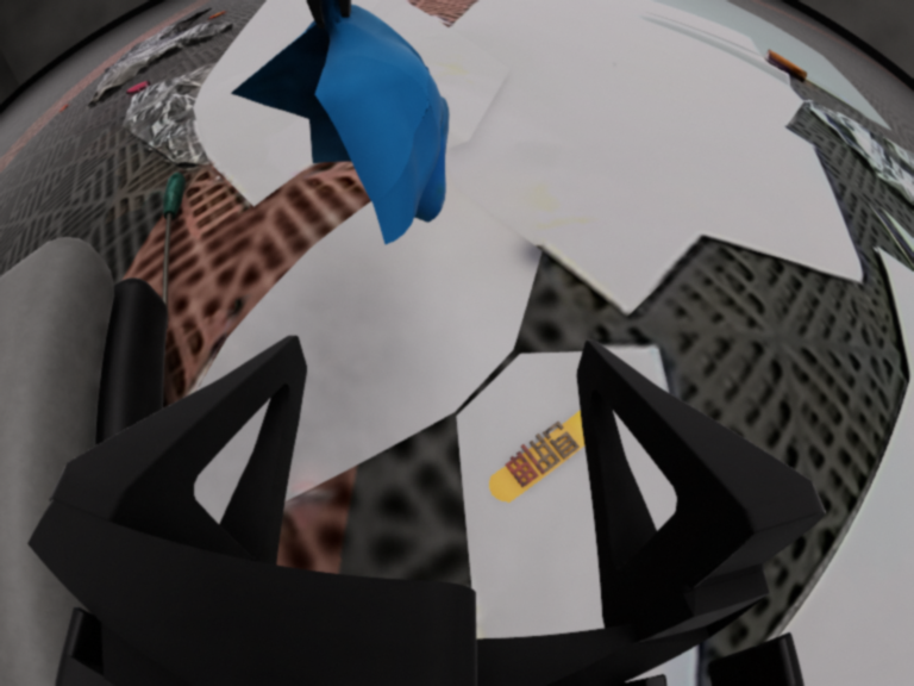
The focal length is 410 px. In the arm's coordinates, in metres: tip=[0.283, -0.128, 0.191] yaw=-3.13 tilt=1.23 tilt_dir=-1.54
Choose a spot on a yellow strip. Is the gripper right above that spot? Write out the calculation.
Yellow strip: at (569, 435)
Spot straight below the gripper: (459, 480)
Error right in the picture ≈ 0.084 m
Error up in the picture ≈ 0.033 m
Picture right, in the arm's axes = (cos(yaw), sin(yaw)) = (cos(-3.13), sin(-3.13)) = (-1.000, -0.012)
Picture up, in the arm's axes = (-sin(yaw), cos(yaw)) = (0.012, -1.000)
Move = error right * picture right + error up * picture up = 0.084 * (-1.000, -0.012) + 0.033 * (0.012, -1.000) = (-0.084, -0.034) m
Goal = tip + move = (0.283, -0.128) + (-0.084, -0.034) = (0.199, -0.162) m
Length of the move = sqrt((-0.084)^2 + (-0.034)^2) = 0.091 m
Lined up (within 0.02 m)? 0.091 >= 0.02, so no
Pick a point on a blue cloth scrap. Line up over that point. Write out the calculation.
Blue cloth scrap: at (331, 70)
Spot straight below the gripper: (459, 480)
Error right in the picture ≈ -0.047 m
Error up in the picture ≈ 0.108 m
Picture right, in the arm's axes = (cos(yaw), sin(yaw)) = (cos(-3.13), sin(-3.13)) = (-1.000, -0.012)
Picture up, in the arm's axes = (-sin(yaw), cos(yaw)) = (0.012, -1.000)
Move = error right * picture right + error up * picture up = -0.047 * (-1.000, -0.012) + 0.108 * (0.012, -1.000) = (0.048, -0.107) m
Goal = tip + move = (0.283, -0.128) + (0.048, -0.107) = (0.331, -0.235) m
Length of the move = sqrt(0.048^2 + (-0.107)^2) = 0.117 m
Lined up already (within 0.02 m)? 0.117 >= 0.02, so no
